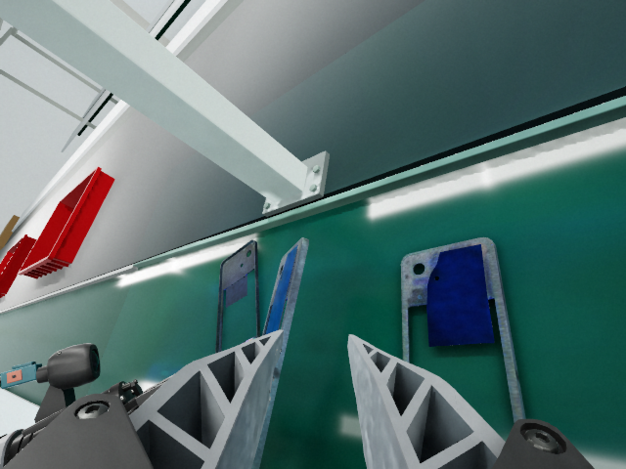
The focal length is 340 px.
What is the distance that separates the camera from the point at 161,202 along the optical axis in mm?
797

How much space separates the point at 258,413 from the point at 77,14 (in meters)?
0.320

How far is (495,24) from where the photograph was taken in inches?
13.30

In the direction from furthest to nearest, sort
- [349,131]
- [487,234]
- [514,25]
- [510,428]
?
[349,131], [514,25], [487,234], [510,428]

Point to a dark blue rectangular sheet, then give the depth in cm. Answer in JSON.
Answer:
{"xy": [467, 293], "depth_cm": 25.0}

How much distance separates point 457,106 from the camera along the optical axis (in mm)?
324

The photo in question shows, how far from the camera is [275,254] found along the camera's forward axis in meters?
0.440

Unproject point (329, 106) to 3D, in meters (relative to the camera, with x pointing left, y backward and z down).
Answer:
(-0.023, -0.482, -0.182)

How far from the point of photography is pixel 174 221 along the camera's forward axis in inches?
27.10

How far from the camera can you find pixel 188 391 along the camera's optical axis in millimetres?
71

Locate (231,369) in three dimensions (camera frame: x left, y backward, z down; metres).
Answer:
(0.021, -0.088, 0.035)

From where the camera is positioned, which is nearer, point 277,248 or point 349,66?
point 277,248

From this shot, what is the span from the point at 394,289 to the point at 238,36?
3.296ft

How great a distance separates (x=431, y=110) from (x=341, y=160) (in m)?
0.113

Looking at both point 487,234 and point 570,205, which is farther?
point 487,234

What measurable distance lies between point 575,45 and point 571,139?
0.081 m

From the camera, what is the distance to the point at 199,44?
147.9 cm

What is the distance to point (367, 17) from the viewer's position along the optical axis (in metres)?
0.525
